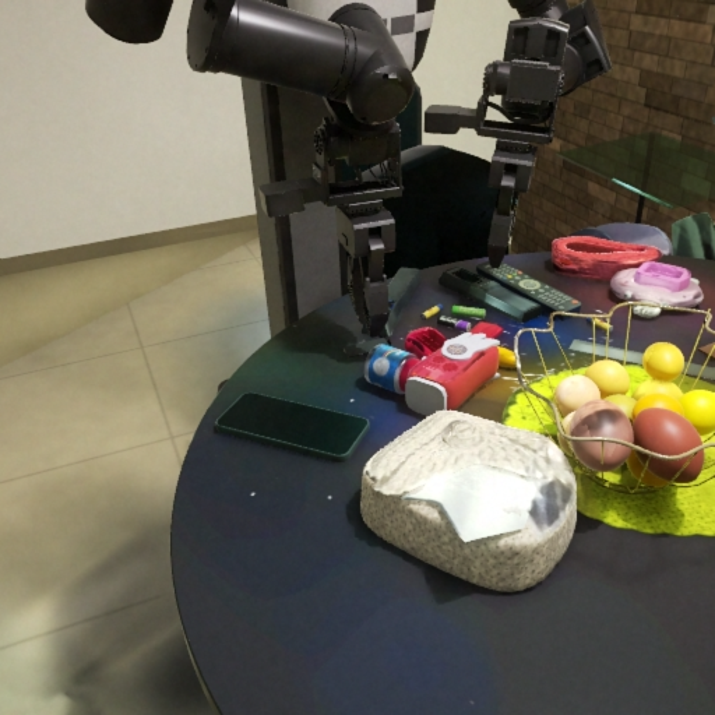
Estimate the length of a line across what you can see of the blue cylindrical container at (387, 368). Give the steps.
True size: about 5.2 cm
Opposite edges: (381, 386), (395, 347)
Size in the image = sqrt((395 - 381)^2 + (386 - 347)^2) = 41 px
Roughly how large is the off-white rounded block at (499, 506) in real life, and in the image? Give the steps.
True size: about 20.7 cm
Opposite edges: (367, 462), (573, 531)
Size in the image = sqrt((573 - 367)^2 + (531 - 462)^2) = 217 px
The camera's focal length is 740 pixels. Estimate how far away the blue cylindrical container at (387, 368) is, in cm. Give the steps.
Distance from the camera = focal length * true size / size in the image = 740 * 5.2 / 41 = 93.9 cm
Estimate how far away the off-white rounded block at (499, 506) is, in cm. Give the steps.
Distance from the camera = focal length * true size / size in the image = 740 * 20.7 / 217 = 70.6 cm
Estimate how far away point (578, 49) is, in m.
1.169
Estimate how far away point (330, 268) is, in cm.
145.7
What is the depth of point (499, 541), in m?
0.646
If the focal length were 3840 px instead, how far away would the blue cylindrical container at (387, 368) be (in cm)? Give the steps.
Distance from the camera = focal length * true size / size in the image = 3840 * 5.2 / 41 = 487.0 cm
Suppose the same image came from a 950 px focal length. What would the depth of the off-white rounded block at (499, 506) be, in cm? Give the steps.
Distance from the camera = focal length * true size / size in the image = 950 * 20.7 / 217 = 90.6 cm
